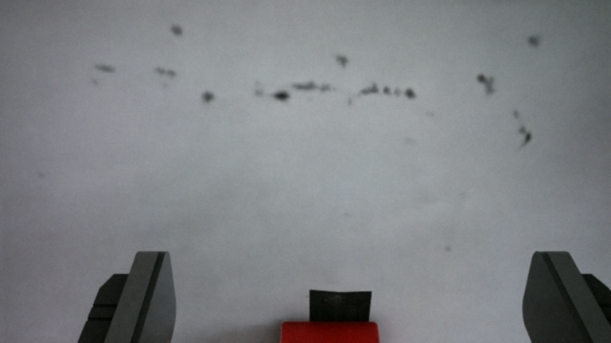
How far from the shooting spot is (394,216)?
0.293m

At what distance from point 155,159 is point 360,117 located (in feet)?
0.287

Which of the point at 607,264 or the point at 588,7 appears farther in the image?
the point at 607,264

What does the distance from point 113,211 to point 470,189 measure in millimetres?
156

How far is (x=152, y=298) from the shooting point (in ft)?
0.455

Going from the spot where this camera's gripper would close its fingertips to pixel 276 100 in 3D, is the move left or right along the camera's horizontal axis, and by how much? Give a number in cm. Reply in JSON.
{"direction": "left", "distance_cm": 2.2}

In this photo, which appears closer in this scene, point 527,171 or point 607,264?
point 527,171

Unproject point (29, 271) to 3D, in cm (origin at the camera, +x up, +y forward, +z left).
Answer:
(-4.6, 30.9, 12.8)

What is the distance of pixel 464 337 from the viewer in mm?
329

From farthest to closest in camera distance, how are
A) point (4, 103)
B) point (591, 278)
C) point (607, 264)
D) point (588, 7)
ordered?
point (607, 264) > point (4, 103) > point (588, 7) > point (591, 278)

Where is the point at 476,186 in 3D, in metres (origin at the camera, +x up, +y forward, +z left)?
(-0.007, 0.285, -0.073)

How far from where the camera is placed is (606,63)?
0.257m

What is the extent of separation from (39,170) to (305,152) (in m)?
0.113

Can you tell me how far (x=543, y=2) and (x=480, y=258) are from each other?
4.65 inches

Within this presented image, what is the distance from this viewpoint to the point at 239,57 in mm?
256

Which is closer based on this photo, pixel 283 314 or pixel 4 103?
pixel 4 103

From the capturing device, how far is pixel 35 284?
31.3 cm

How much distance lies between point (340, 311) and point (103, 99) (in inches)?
5.81

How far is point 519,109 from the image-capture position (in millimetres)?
267

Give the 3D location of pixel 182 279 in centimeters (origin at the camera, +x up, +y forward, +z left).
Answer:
(-5.1, 31.1, 5.7)

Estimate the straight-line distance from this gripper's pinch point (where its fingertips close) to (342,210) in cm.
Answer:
12.6

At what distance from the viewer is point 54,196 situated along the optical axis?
0.288 m

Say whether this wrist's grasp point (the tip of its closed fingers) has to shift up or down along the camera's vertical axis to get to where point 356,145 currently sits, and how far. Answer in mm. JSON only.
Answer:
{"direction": "up", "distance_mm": 34}

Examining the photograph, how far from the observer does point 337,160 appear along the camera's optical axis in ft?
0.915

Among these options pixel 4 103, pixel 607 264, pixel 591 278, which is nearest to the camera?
pixel 591 278

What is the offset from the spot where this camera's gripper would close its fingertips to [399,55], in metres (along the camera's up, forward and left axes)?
(0.068, 0.090, -0.025)

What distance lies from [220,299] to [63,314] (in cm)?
7.8
